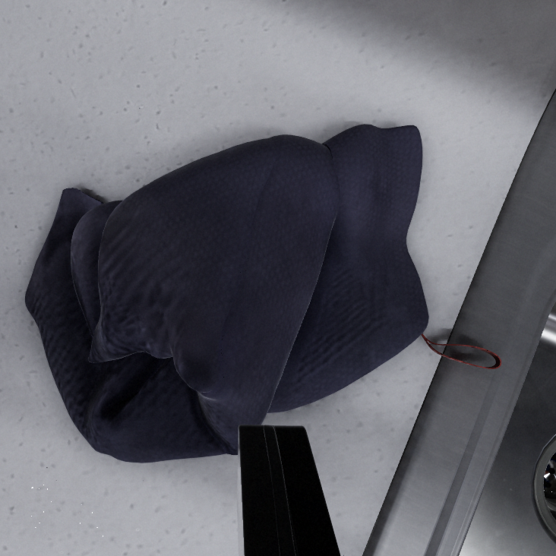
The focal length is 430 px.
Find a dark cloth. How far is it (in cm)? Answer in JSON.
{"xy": [273, 238], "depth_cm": 19.4}
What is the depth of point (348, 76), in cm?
25.8
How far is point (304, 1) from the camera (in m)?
0.263
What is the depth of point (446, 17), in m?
0.262
